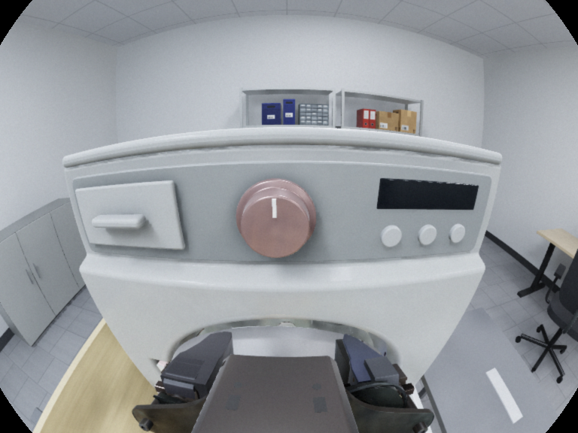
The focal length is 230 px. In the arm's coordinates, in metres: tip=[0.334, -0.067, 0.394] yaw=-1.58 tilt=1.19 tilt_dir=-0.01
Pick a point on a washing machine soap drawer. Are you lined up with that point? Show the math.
Washing machine soap drawer: at (114, 221)
Going straight down, the gripper lands: below the picture
Gap right in the picture ≈ -0.117 m
Gap up in the picture ≈ 0.041 m
Picture right, in the arm's axes = (cos(yaw), sin(yaw)) = (cos(-1.58), sin(-1.58)) = (-0.009, -1.000)
Picture up, in the arm's axes = (-sin(yaw), cos(yaw)) = (1.000, -0.009)
Move = gap right × picture right + gap up × picture up = -0.117 × (-0.009, -1.000) + 0.041 × (1.000, -0.009) = (0.042, 0.117) m
New position = tip + move = (0.334, -0.067) + (0.042, 0.117) = (0.376, 0.050) m
Length of the move = √(0.042² + 0.117²) = 0.124 m
Lined up (within 0.02 m)? 0.124 ≥ 0.02, so no
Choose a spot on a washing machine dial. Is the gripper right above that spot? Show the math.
Washing machine dial: at (269, 209)
Going straight down, the gripper lands: below the picture
Gap right in the picture ≈ -0.008 m
Gap up in the picture ≈ 0.040 m
Picture right, in the arm's axes = (cos(yaw), sin(yaw)) = (cos(-1.58), sin(-1.58)) = (-0.009, -1.000)
Picture up, in the arm's axes = (-sin(yaw), cos(yaw)) = (1.000, -0.009)
Move = gap right × picture right + gap up × picture up = -0.008 × (-0.009, -1.000) + 0.040 × (1.000, -0.009) = (0.040, 0.008) m
New position = tip + move = (0.334, -0.067) + (0.040, 0.008) = (0.374, -0.059) m
Length of the move = √(0.040² + 0.008²) = 0.041 m
Lined up (within 0.02 m)? 0.041 ≥ 0.02, so no
